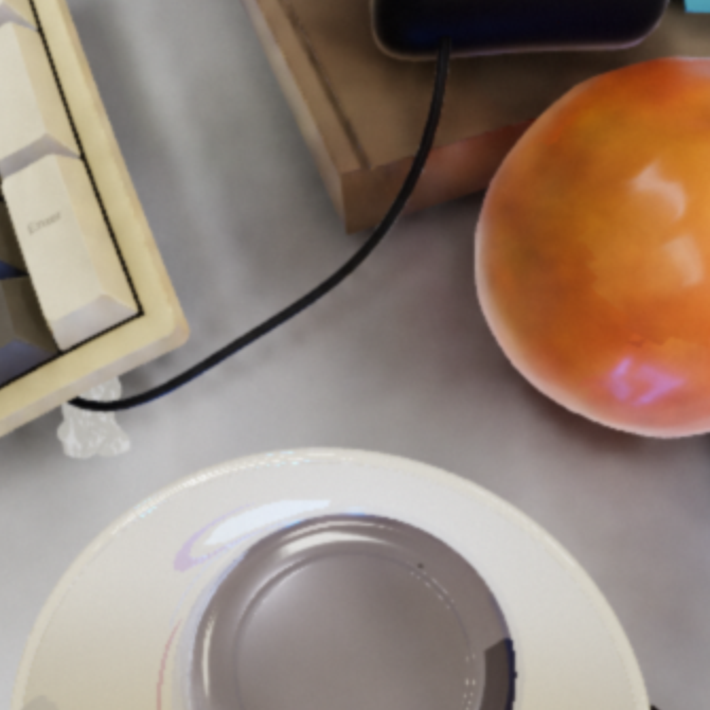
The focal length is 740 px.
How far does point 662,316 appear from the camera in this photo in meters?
0.109

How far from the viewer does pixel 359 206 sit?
0.171 m

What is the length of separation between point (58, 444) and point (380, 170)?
3.97 inches

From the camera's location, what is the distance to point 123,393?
6.97 inches

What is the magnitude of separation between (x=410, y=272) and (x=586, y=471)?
6.4cm

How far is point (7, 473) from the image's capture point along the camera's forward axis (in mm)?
173

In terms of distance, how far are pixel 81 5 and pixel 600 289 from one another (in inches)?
7.48

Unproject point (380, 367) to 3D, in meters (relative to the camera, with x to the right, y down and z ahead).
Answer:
(0.006, 0.003, 0.176)

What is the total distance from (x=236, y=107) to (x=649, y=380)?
0.135m

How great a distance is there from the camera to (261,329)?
165 mm

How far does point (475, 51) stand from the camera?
0.512 ft

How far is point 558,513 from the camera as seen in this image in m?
0.165

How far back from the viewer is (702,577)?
160 millimetres

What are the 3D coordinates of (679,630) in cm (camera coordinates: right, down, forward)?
(7.8, 6.3, 15.7)

